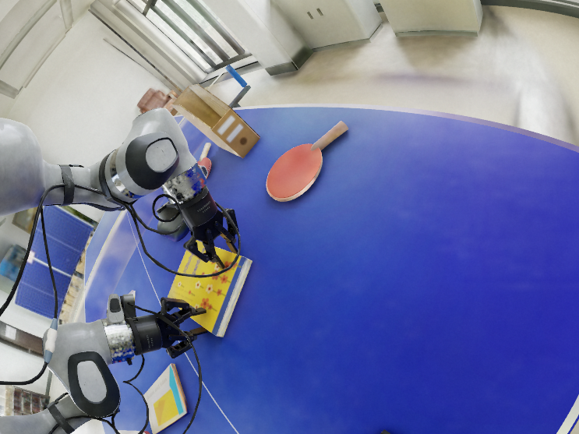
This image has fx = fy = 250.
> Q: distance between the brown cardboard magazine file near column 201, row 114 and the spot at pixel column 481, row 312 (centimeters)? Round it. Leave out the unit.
96
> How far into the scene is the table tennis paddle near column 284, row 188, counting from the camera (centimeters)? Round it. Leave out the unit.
58
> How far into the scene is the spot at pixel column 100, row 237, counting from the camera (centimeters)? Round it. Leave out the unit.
165
